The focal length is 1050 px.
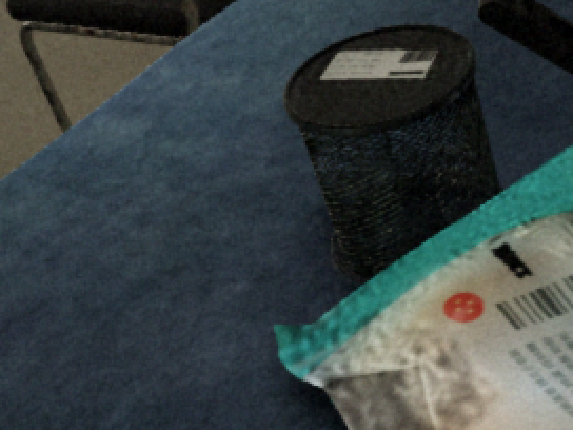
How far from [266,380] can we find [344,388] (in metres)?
0.062

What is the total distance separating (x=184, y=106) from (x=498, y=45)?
0.660ft

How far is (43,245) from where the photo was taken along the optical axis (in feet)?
1.931

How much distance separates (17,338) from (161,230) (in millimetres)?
95

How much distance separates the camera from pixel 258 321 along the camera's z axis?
1.589 ft

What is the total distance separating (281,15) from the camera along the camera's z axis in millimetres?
744

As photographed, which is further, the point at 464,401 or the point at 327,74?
the point at 327,74

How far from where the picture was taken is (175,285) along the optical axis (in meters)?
0.524

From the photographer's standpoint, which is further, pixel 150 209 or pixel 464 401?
pixel 150 209

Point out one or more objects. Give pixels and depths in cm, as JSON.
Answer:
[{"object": "black mesh pen holder", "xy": [413, 74], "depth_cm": 44.1}]

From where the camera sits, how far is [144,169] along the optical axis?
0.624 m

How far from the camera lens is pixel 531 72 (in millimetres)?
589

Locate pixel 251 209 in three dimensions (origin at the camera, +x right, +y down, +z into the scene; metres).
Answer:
(-0.019, -0.003, 0.559)

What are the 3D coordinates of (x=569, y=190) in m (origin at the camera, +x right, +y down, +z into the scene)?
(0.115, -0.010, 0.430)

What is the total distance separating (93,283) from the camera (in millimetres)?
545

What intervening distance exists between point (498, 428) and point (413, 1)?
418mm

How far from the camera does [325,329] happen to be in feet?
1.395

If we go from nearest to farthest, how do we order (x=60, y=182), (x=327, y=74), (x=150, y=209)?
(x=327, y=74) → (x=150, y=209) → (x=60, y=182)
